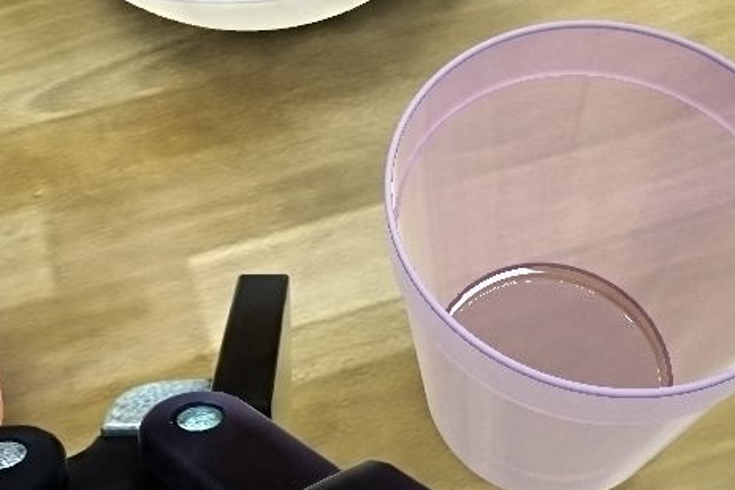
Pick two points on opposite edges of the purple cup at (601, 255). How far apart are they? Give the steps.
Real size ≈ 7.6 cm
Endpoints: (449, 61), (717, 404)
Size in pixels = sqrt((717 - 449)^2 + (404 - 61)^2) = 435 px
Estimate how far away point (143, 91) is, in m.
0.304
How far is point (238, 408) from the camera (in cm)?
11.2
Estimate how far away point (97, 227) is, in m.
0.281
